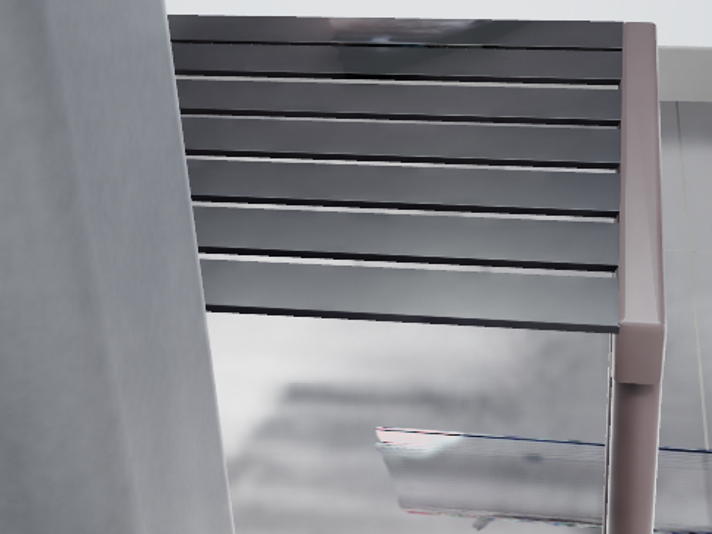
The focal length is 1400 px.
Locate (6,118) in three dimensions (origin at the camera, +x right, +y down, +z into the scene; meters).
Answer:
(-0.082, -0.035, 0.331)

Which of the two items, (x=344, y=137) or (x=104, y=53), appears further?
(x=344, y=137)

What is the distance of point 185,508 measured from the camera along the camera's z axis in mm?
471

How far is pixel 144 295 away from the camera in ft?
1.366

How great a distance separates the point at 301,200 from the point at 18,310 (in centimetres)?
35.6

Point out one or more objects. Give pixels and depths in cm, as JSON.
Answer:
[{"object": "stool", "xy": [517, 245], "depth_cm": 65.8}]

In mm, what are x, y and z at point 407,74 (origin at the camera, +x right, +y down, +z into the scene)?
(30, -113, 820)

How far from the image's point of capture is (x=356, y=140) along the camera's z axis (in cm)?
75.4

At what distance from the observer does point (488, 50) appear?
0.841 meters

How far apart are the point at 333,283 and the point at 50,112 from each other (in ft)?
1.010

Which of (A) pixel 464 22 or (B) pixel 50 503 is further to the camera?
(A) pixel 464 22

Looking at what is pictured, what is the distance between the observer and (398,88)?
804mm

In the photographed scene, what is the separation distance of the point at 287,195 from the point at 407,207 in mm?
62

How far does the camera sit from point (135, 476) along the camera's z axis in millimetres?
416

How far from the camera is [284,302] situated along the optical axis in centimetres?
62.8

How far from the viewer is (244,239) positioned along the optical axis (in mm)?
674

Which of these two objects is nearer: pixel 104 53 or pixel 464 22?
pixel 104 53

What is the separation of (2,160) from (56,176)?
1.8 cm
